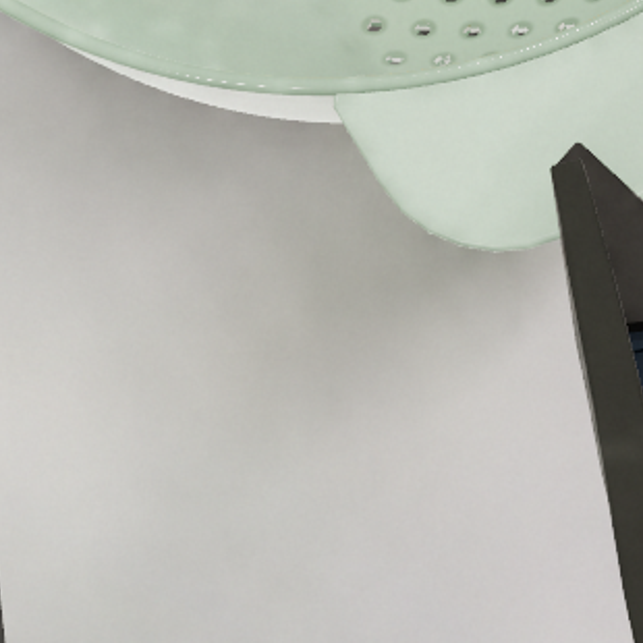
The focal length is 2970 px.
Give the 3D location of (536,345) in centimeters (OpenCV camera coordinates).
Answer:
(3.5, 0.4, 49.0)

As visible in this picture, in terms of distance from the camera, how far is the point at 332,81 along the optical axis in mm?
400

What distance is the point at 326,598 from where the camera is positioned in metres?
0.489

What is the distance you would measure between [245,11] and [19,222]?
5.5 centimetres

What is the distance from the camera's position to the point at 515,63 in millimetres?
398

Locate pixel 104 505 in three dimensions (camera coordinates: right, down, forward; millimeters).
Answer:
(-36, 31, 494)

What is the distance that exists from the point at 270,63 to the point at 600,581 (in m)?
0.100

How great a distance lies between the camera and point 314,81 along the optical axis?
0.400 metres

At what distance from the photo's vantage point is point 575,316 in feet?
1.013

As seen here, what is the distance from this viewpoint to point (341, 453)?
49.1cm

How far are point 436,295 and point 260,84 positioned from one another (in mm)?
101

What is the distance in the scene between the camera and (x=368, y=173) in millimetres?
497

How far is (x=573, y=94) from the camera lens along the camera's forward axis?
0.397 meters

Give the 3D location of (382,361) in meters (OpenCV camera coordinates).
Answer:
(0.010, 0.007, 0.493)

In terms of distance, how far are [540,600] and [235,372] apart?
0.207ft

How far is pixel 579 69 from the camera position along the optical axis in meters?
0.397
